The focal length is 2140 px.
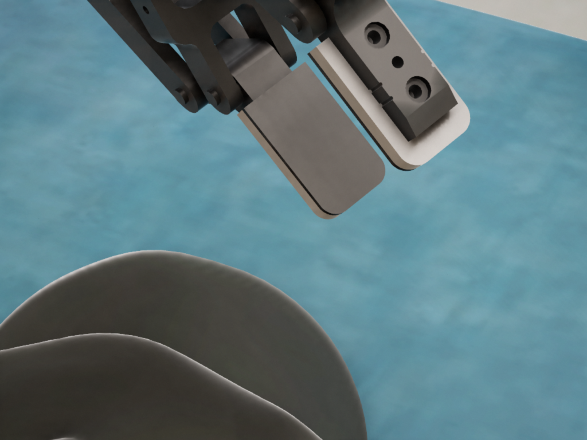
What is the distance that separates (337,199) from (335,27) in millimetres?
73

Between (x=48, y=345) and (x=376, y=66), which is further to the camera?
(x=48, y=345)

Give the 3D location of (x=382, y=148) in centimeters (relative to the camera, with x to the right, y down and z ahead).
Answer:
(2.1, -1.7, 50.8)

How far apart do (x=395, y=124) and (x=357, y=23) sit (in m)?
0.03

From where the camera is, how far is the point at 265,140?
558mm

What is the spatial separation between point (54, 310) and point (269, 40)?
0.17 metres

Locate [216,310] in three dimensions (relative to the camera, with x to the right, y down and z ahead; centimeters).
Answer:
(-2.5, 3.0, 70.4)

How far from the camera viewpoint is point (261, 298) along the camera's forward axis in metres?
0.71

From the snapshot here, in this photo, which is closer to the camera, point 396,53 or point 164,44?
point 396,53

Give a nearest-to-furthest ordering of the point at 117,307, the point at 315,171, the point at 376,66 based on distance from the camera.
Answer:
1. the point at 376,66
2. the point at 315,171
3. the point at 117,307

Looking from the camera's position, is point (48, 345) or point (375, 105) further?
point (48, 345)

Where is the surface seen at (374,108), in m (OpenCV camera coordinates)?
(0.019, -0.026, 0.503)

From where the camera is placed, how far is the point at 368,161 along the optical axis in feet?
1.85

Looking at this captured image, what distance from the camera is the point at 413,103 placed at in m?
0.50

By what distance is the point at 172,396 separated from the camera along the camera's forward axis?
569 millimetres

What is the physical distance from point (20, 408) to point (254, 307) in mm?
157

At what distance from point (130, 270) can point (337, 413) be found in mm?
83

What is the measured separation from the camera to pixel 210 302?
705 mm

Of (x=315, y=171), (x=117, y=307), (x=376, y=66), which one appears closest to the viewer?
(x=376, y=66)

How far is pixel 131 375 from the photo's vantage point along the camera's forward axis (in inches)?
22.59

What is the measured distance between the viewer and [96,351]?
1.919 ft

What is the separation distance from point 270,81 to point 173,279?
15.8cm

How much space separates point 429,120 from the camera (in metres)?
0.50
